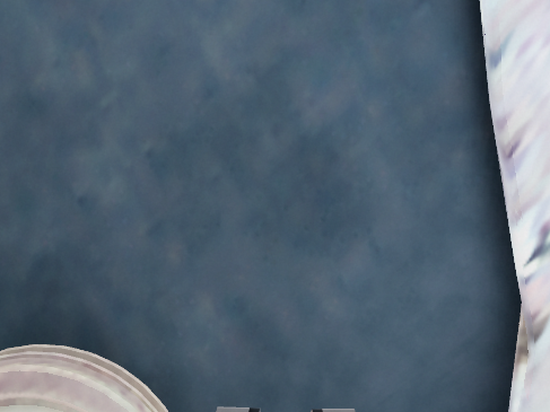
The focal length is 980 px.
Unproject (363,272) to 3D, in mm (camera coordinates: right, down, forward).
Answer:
(26, 20, 290)

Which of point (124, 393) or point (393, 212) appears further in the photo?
point (393, 212)

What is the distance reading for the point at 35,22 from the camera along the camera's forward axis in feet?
0.951

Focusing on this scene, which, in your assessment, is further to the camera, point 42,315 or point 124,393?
point 42,315

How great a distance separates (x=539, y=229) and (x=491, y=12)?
5.8cm

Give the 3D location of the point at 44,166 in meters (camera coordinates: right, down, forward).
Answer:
(-0.069, -0.012, 0.297)

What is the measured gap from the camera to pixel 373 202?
286 millimetres

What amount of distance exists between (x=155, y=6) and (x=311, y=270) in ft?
0.291

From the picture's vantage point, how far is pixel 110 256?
11.75 inches

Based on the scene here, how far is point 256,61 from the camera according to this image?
0.931 feet

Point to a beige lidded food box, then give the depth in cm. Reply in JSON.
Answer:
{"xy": [96, 366], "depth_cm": 24.7}

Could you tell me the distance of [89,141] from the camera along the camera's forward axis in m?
0.294

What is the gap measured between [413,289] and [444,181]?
33mm

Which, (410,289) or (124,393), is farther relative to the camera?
(410,289)

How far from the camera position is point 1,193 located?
11.79 inches

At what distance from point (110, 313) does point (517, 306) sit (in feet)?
0.404

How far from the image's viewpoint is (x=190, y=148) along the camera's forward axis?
29.0 cm

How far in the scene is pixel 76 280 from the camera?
0.301 meters
